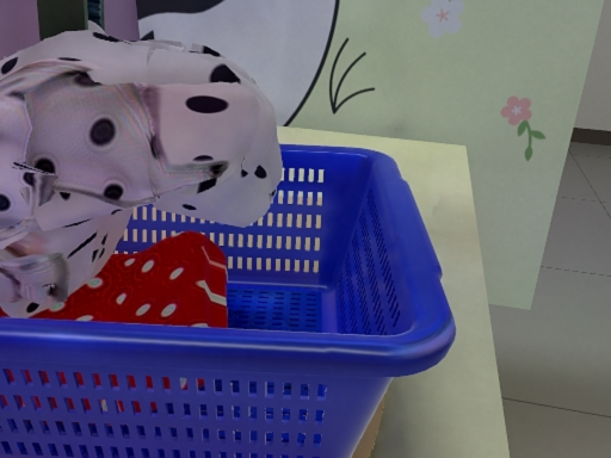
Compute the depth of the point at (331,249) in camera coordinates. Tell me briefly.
Roughly 47.3 cm.
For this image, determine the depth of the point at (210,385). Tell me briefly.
26.1 cm.
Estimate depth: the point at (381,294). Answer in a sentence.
That's 32.5 cm.
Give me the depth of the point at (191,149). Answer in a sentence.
Its depth is about 29.2 cm.
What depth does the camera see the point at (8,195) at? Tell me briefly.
Somewhere near 27.3 cm.
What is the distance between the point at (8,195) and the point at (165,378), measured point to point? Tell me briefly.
~12.0 cm
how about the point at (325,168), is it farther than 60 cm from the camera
no
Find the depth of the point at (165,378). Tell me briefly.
32.0 cm from the camera.
